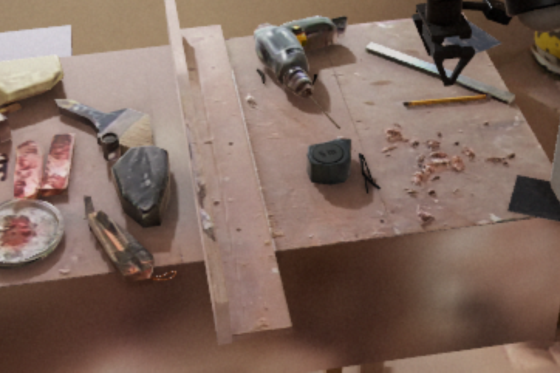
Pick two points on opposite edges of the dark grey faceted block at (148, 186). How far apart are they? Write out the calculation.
Physical span: about 8.9 cm
Endpoints: (114, 186), (169, 186)
Span in pixels = 169 - 114 = 55 px
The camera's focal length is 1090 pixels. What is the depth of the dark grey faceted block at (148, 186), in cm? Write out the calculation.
Distance = focal length * physical span / span in pixels = 1090 * 8.9 / 55 = 176.4 cm
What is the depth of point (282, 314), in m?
1.535
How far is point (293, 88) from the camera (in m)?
1.934
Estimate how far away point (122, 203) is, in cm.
172.9
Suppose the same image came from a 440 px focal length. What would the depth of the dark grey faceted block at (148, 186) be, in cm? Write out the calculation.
Distance = focal length * physical span / span in pixels = 440 * 8.9 / 55 = 71.2 cm
